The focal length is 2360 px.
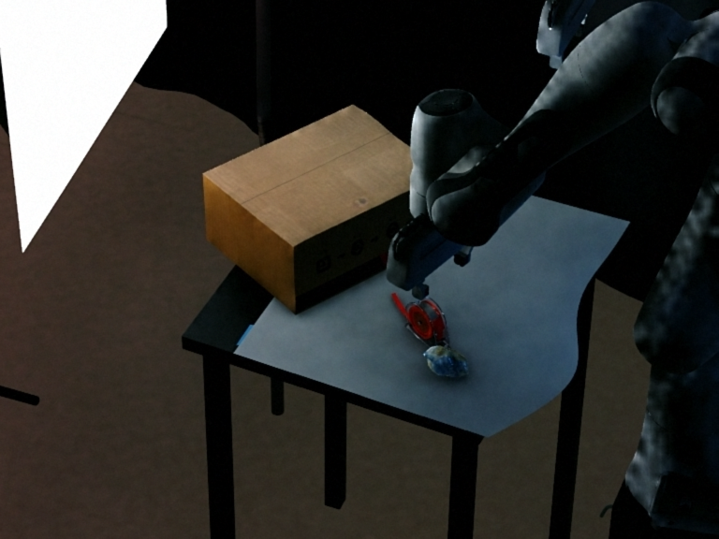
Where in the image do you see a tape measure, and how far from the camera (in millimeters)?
(419, 325), 3349 millimeters

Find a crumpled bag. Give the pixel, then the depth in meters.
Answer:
(458, 361), 3.276 meters

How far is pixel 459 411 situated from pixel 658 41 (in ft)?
2.38

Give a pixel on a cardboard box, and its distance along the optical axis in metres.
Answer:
(330, 197), 3.405 metres

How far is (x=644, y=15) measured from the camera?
273.4 centimetres

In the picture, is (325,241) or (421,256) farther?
(325,241)

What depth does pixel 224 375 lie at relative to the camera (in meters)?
3.42

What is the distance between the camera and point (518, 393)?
3.28m

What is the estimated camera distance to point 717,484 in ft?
9.96

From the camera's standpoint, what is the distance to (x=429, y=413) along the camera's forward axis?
3244 millimetres

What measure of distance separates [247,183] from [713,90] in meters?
0.97

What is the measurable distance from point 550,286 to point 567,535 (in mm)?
665

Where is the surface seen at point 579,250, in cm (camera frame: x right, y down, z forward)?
(32.7, -2.9, 351.9)

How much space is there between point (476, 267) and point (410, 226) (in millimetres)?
436

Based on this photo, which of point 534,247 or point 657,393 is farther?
point 534,247

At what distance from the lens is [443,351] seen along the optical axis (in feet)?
10.74

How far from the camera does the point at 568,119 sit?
281.2 cm

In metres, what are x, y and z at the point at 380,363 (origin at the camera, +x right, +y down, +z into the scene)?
(0.030, 0.132, 3.321)

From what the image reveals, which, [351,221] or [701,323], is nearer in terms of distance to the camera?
[701,323]

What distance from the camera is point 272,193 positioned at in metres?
3.41
